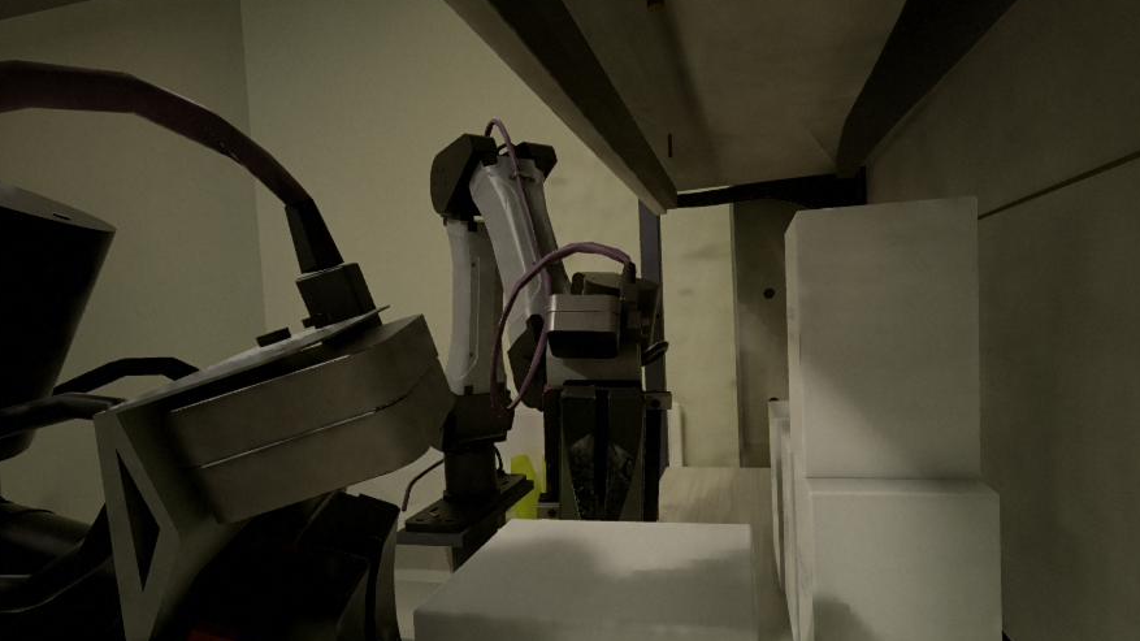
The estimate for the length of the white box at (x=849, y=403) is 14.7 centimetres.
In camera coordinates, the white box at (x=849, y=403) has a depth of 32.1 centimetres.
